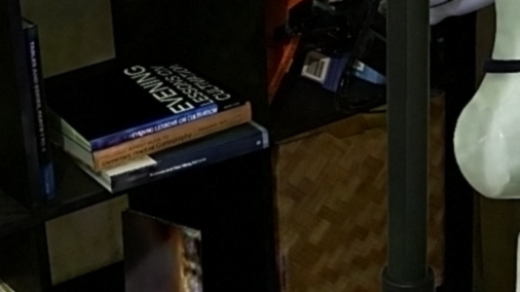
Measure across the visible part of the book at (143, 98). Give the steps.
Actual size: about 23.8 cm
Endpoints: (51, 125), (213, 78)
Size in the image = sqrt((213 - 51)^2 + (125 - 78)^2) = 169 px
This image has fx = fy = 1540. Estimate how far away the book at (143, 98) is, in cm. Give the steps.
Distance from the camera = focal length * actual size / size in the image = 1540 * 23.8 / 169 = 216.9 cm
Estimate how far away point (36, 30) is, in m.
1.860
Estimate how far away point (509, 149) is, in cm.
140.3
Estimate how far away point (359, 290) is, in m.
2.294
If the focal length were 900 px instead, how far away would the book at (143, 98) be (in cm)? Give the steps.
Distance from the camera = focal length * actual size / size in the image = 900 * 23.8 / 169 = 126.7 cm
